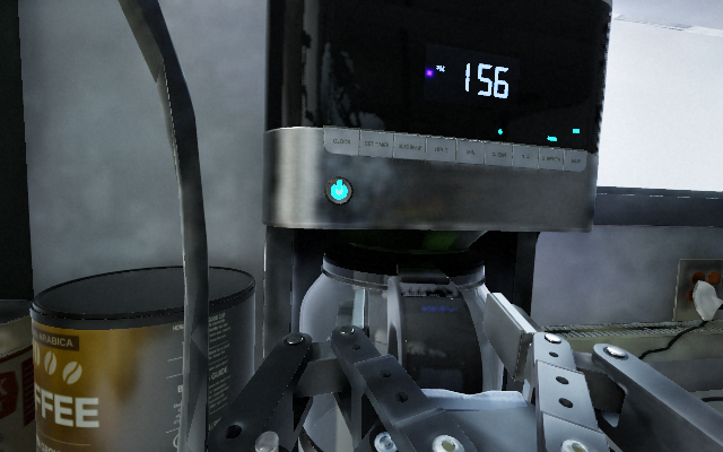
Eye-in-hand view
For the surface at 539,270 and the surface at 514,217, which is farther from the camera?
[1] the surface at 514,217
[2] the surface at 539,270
2
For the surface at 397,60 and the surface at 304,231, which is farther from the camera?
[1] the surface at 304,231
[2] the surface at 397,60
1
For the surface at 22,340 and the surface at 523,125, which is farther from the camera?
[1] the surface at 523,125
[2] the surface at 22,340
2
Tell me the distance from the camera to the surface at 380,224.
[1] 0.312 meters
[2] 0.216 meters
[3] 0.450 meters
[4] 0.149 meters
4
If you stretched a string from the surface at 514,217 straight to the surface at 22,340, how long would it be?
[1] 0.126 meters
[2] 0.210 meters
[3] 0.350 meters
3
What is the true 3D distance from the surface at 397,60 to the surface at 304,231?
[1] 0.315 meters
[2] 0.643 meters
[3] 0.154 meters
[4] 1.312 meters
3
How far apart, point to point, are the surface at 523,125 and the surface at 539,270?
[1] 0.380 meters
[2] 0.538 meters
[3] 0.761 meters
2
